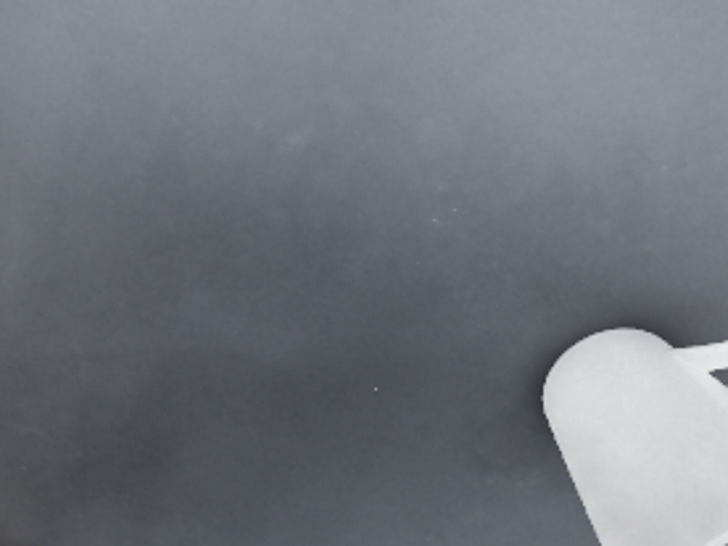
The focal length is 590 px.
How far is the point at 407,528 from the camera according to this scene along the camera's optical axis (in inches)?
12.66

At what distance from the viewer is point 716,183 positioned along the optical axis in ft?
0.843

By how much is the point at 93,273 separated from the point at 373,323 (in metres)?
0.126

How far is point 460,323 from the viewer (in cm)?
27.6

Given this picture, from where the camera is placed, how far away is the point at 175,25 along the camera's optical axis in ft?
0.741

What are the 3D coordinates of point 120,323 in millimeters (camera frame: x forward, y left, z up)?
(268, 112, -25)

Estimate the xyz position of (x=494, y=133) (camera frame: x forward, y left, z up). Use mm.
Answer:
(245, -53, 55)

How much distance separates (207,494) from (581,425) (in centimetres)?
19.5

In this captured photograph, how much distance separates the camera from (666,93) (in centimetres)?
24.3

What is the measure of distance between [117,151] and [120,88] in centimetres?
2.4

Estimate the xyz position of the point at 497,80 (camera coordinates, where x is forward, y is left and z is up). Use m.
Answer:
(0.238, -0.052, 0.074)

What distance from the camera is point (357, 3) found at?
0.742 ft

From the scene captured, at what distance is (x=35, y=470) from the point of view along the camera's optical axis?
0.968ft

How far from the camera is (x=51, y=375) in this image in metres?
0.276

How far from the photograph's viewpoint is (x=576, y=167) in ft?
0.826
